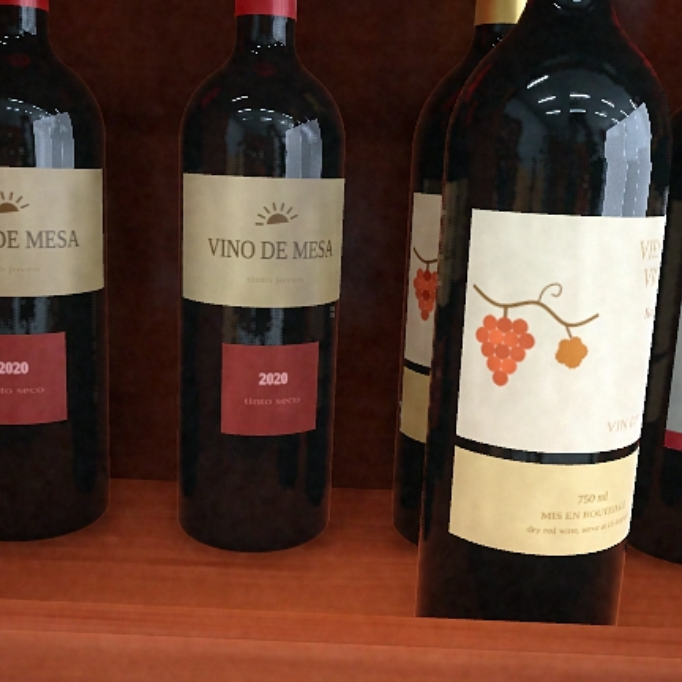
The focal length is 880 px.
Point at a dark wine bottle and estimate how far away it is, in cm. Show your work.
Location: (250, 464)
Opposite edges: (178, 275), (340, 276)
Apparent span = √((340 - 178)² + (276 - 275)²) = 162 px
True span ≈ 7.1 cm
Depth = focal length × true span / apparent span = 880 × 7.1 / 162 = 38.6 cm
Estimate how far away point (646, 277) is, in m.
0.28
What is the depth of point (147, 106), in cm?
44.1
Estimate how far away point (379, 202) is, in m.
0.45
